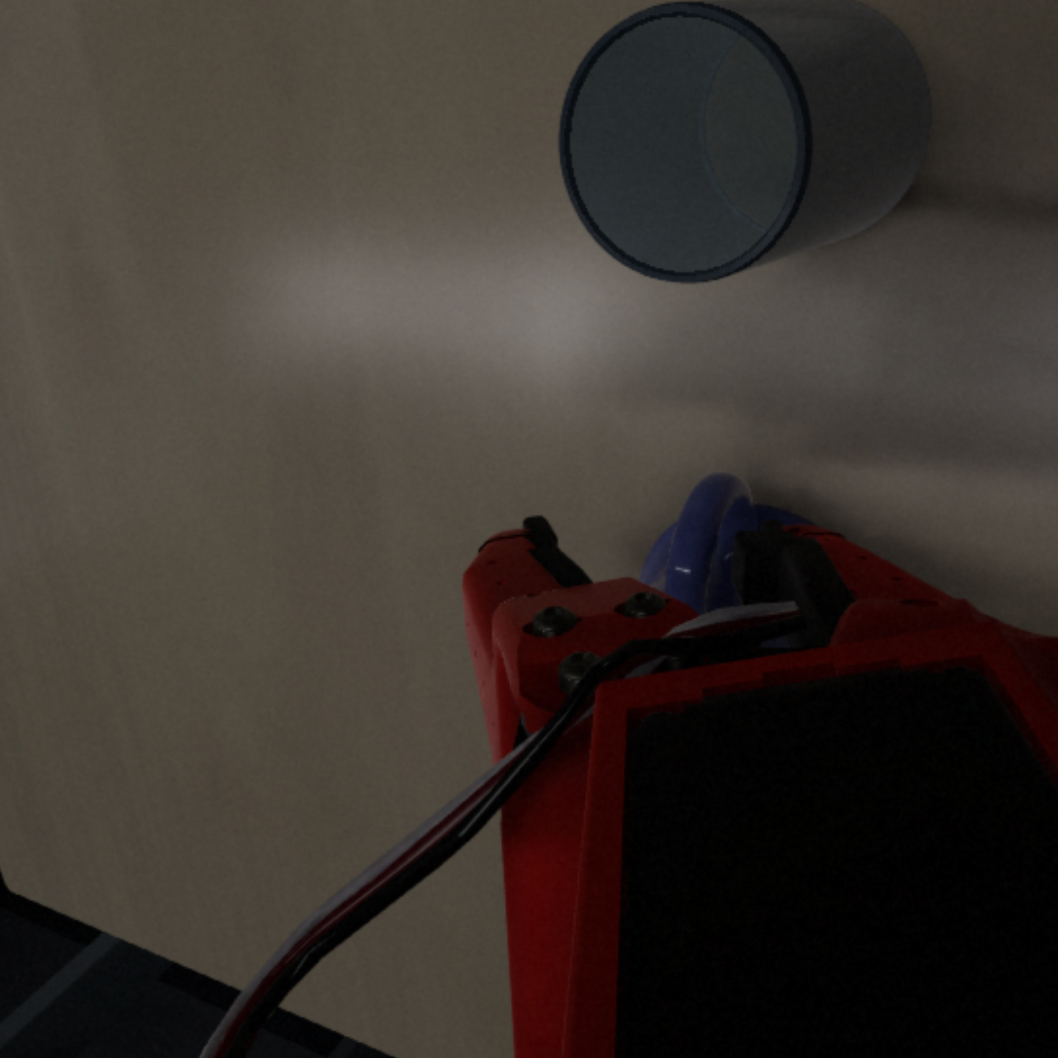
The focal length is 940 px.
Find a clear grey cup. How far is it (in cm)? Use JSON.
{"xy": [693, 183], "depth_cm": 12.4}
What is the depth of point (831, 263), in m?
0.188
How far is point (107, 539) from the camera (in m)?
0.320
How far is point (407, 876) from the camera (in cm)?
7.2
